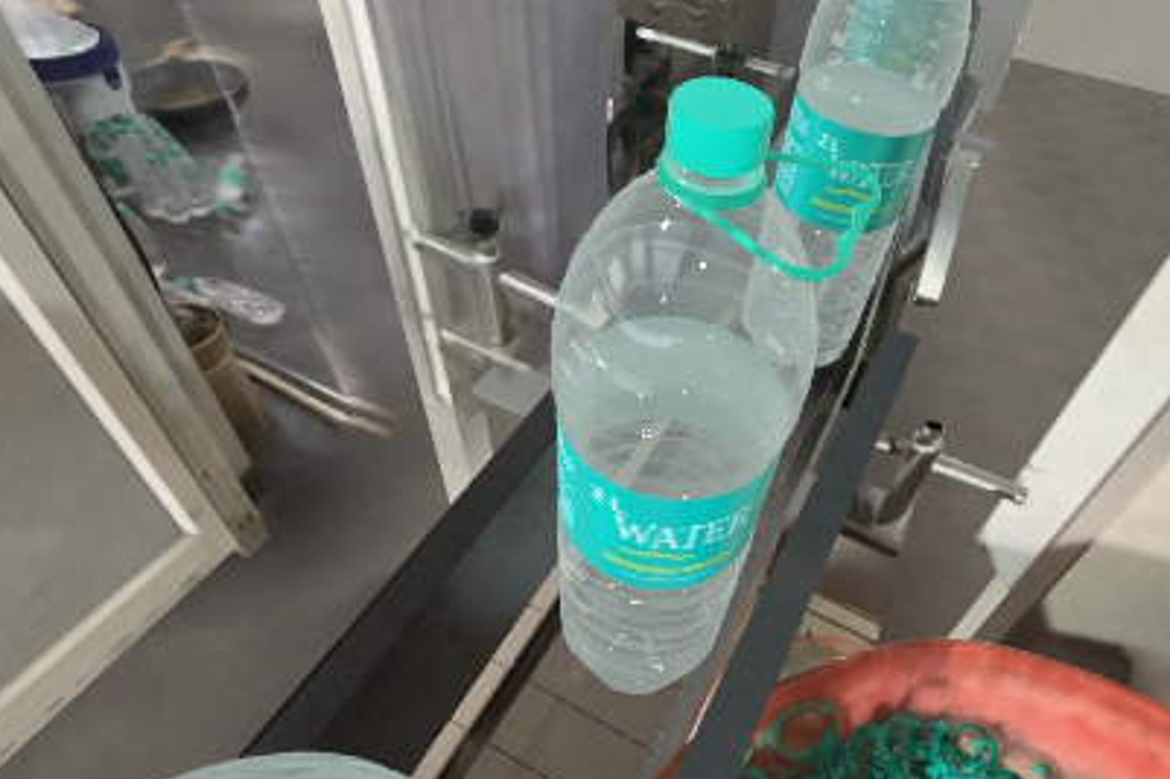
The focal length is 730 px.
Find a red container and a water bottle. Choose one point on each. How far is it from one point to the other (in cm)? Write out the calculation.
Red container: at (1028, 704), depth ≈ 42.2 cm
Water bottle: at (652, 436), depth ≈ 23.2 cm
Offset across the image ≈ 26.9 cm
Depth offset = 42.2 - 23.2 = 19.0 cm
Total distance = √(offset across the image² + depth offset²) = √(26.9² + 19.0²) = 32.9 cm
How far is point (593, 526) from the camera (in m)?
0.293
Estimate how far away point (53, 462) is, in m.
1.029
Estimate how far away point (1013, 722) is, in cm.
42.6
